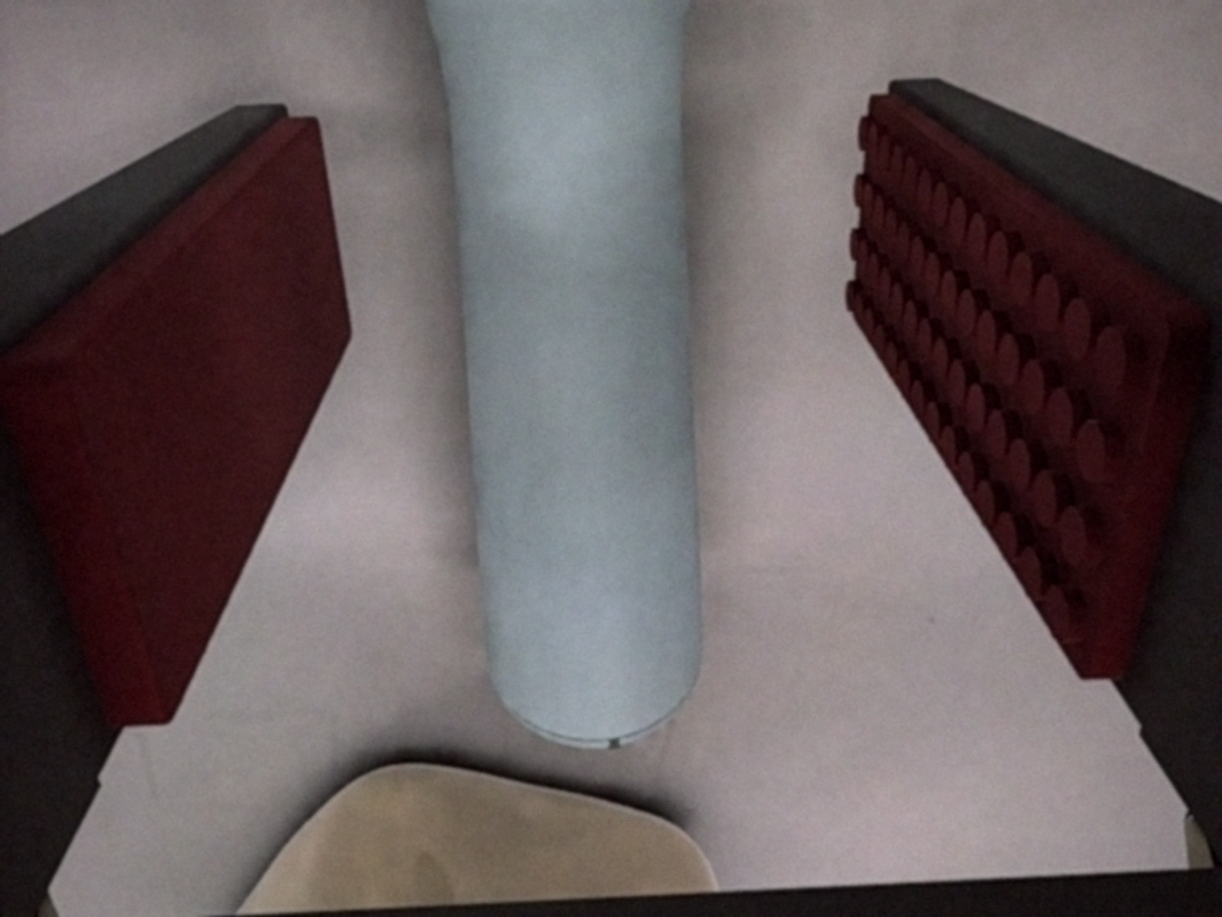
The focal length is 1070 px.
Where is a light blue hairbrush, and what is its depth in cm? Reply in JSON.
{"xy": [607, 449], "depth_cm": 11.0}
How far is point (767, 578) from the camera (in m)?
0.174
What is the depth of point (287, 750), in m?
0.182
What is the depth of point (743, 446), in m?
0.155
